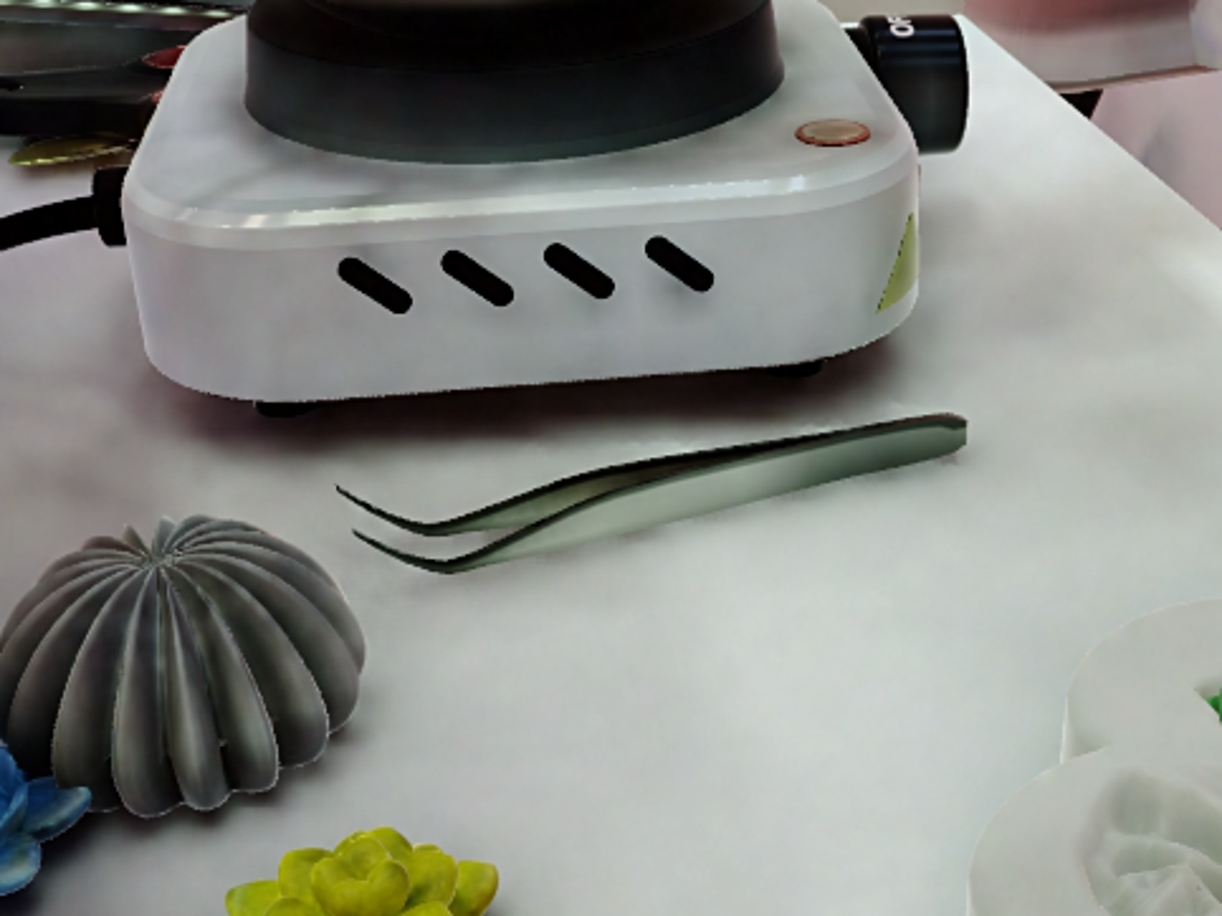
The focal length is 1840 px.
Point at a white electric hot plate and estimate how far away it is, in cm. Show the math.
Position in the image: (760, 201)
Edge pixels: (94, 213), (917, 161)
Span in pixels = sqrt((917 - 94)^2 + (213 - 161)^2) = 825 px
True span: about 16.0 cm
Distance from the camera = focal length * true span / span in pixels = 1840 * 16.0 / 825 = 35.7 cm
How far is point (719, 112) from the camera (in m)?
0.361
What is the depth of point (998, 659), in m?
0.290
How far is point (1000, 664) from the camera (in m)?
0.289
